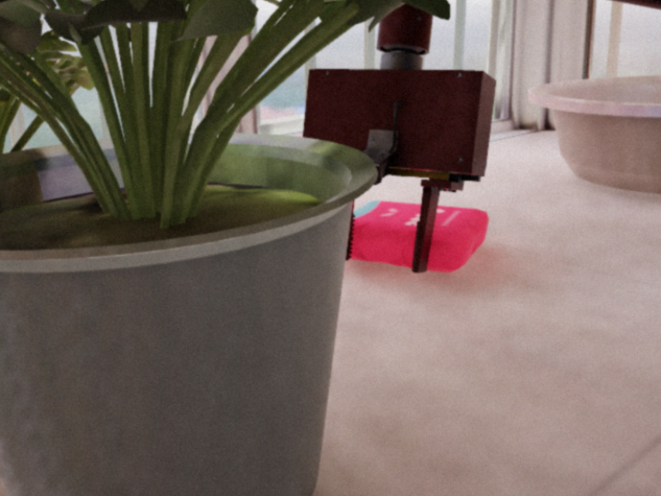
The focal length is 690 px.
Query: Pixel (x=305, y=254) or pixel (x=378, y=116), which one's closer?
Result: Should be pixel (x=305, y=254).
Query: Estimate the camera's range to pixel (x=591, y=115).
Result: Looks like 0.837 metres.
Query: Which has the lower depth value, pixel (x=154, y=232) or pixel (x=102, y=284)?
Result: pixel (x=102, y=284)
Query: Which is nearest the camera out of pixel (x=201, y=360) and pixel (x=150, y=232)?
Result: Looks like pixel (x=201, y=360).
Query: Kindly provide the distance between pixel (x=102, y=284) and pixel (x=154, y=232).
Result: Estimated: 0.071 metres.
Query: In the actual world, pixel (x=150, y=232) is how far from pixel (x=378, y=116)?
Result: Around 0.341 metres, point to point.
